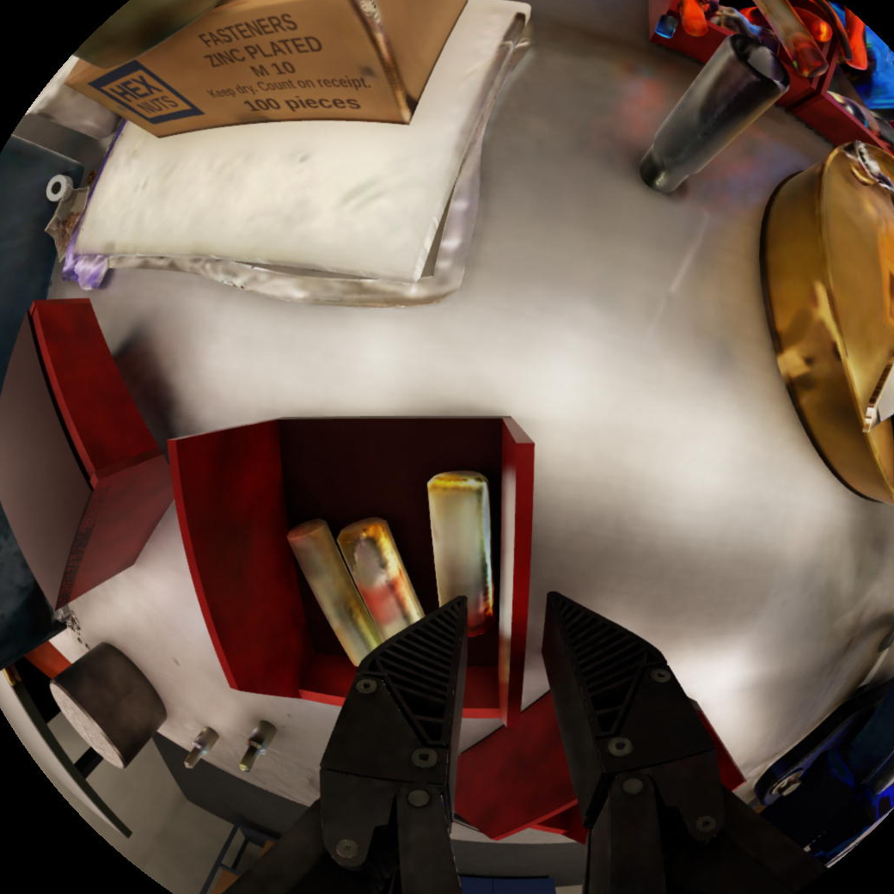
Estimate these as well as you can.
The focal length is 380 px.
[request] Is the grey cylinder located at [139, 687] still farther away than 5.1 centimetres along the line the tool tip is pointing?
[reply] No.
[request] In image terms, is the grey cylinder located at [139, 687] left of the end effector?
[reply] Yes.
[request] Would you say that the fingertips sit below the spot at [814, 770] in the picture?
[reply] No.
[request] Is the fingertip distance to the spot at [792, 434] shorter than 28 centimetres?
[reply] Yes.
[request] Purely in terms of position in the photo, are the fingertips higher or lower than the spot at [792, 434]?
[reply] Lower.
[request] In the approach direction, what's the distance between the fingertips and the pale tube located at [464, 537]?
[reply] About 1.1 centimetres.
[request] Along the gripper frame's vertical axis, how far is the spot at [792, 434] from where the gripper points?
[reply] Up: 6.0 centimetres.
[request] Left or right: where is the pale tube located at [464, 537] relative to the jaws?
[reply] Left.
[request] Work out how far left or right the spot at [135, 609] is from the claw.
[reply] Left: 25.6 centimetres.
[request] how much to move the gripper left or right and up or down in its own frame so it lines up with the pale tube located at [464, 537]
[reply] Left: 1.4 centimetres and up: 2.9 centimetres.
